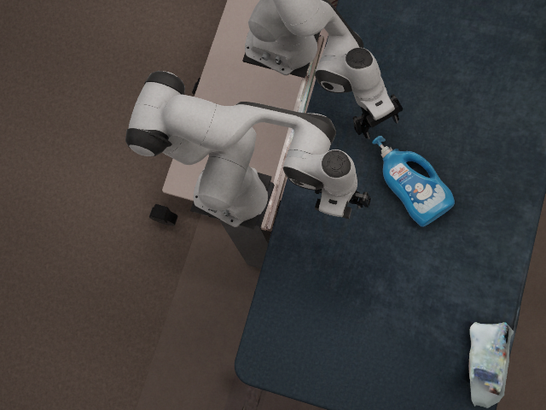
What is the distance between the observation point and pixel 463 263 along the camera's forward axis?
10.916ft

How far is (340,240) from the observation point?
3.39 metres

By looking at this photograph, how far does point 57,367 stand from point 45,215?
22.54 inches

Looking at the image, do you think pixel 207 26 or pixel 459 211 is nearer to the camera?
pixel 459 211

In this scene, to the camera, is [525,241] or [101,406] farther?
[101,406]

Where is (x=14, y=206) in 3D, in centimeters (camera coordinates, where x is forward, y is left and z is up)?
(432.3, 97.0, -0.5)

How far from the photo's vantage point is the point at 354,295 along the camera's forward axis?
3.34 m

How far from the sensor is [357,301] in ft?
10.94

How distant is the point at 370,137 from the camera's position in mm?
3458

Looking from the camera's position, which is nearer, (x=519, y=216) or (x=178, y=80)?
(x=178, y=80)

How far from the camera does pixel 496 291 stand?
3.30 metres

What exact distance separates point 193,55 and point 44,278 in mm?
1008

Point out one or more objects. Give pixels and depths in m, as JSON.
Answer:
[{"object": "blue detergent bottle", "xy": [433, 200], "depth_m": 3.314}, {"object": "white plastic package", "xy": [484, 340], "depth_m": 3.222}]

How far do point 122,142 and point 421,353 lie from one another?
1.60 m

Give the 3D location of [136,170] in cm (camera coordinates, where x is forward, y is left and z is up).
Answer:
(430.5, 50.9, 12.9)

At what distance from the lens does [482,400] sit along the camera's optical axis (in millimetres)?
3204

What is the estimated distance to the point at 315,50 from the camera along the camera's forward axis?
3.53m

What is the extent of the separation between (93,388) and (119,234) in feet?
1.86
